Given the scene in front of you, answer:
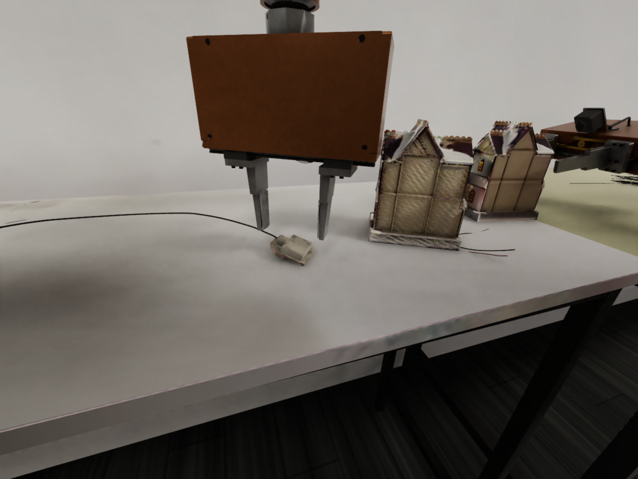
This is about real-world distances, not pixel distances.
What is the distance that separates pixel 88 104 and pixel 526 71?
0.948 meters

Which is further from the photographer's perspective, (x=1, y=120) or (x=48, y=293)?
(x=1, y=120)

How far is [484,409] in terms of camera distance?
0.912 m

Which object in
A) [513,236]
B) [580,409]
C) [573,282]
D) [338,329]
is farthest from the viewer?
[580,409]

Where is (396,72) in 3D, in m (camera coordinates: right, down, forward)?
(0.164, -0.356, 0.586)

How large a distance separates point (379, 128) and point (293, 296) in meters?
0.144

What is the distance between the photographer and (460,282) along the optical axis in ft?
0.818

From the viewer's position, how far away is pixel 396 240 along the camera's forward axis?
0.312 m

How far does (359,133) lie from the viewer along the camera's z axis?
0.206 m

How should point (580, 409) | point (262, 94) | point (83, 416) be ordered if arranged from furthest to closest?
point (580, 409) → point (262, 94) → point (83, 416)

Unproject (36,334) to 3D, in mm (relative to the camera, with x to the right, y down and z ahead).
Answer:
(-183, 62, 178)

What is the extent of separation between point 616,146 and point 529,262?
8.57 inches

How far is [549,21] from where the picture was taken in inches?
25.53

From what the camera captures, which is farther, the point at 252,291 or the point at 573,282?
the point at 573,282

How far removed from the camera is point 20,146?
445 mm

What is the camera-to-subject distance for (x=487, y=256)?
296 mm

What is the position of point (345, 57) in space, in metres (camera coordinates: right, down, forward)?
(0.018, -0.125, 0.188)

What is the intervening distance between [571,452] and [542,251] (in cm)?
92.2

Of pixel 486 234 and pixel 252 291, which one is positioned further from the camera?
pixel 486 234

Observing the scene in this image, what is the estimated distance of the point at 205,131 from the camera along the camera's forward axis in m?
0.240

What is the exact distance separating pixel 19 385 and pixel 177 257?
0.141m

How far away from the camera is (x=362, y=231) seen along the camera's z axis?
346 millimetres

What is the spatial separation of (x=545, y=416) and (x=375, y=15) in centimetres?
124.6
